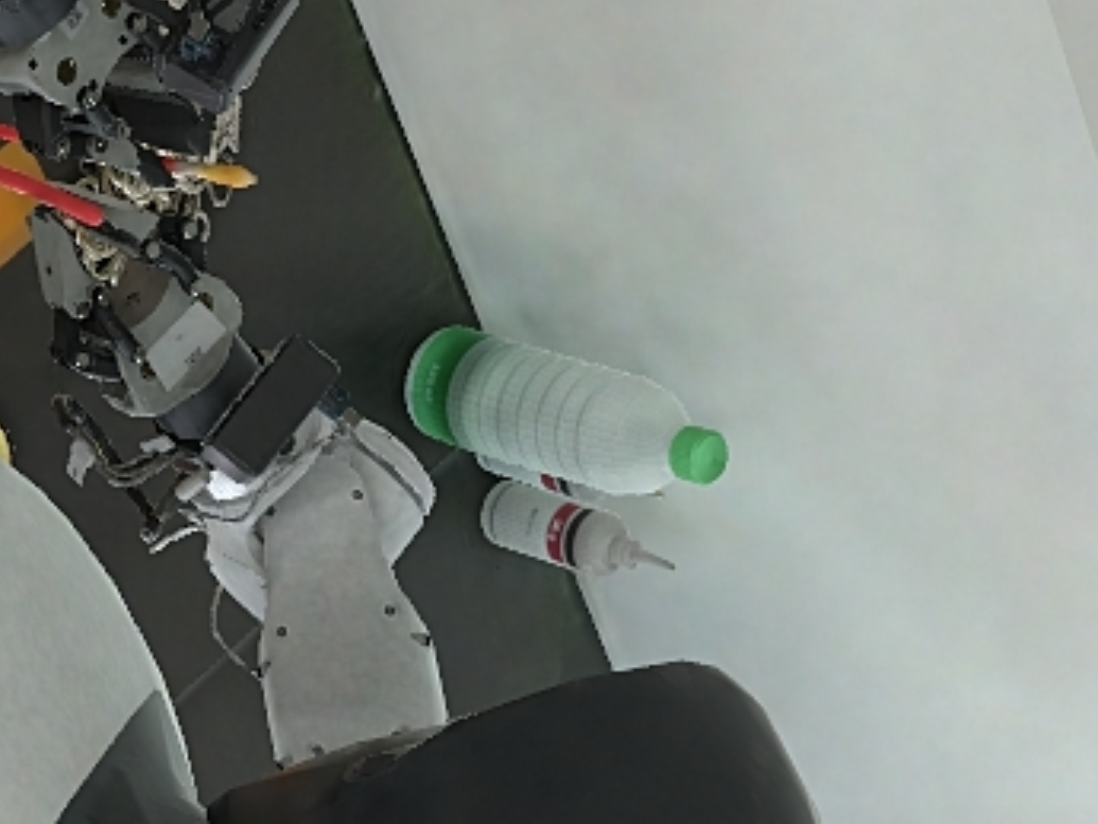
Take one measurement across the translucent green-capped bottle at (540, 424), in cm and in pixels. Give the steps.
Actual size ≈ 6.6 cm
Endpoints: (528, 468), (561, 353)
Apparent size = √((561 - 528)² + (468 - 353)²) = 120 px
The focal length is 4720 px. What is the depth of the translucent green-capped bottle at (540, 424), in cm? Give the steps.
Depth = focal length · actual size / apparent size = 4720 · 6.6 / 120 = 259.6 cm
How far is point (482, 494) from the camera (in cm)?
273.4
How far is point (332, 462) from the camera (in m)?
2.295
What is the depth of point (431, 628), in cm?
272.1
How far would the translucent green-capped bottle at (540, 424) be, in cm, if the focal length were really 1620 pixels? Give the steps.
Depth = focal length · actual size / apparent size = 1620 · 6.6 / 120 = 89.1 cm
